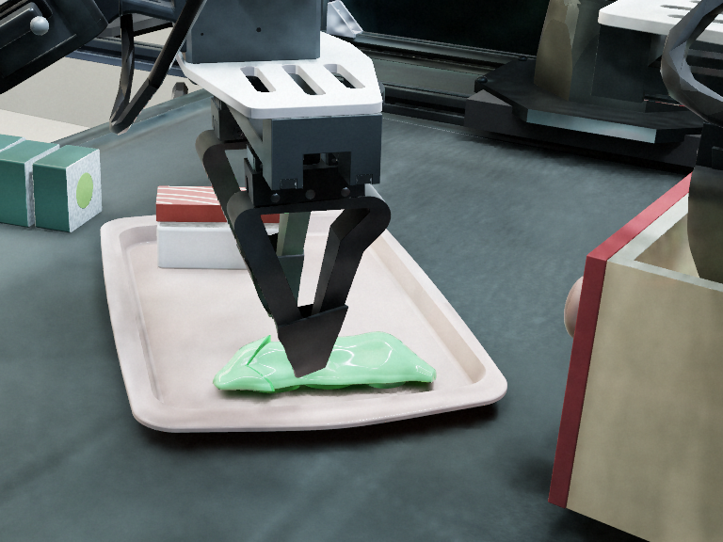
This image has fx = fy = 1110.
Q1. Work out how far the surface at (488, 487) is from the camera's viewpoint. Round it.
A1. 15 in

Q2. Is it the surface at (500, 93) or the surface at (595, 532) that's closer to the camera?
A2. The surface at (595, 532)

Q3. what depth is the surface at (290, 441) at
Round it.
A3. 16 in

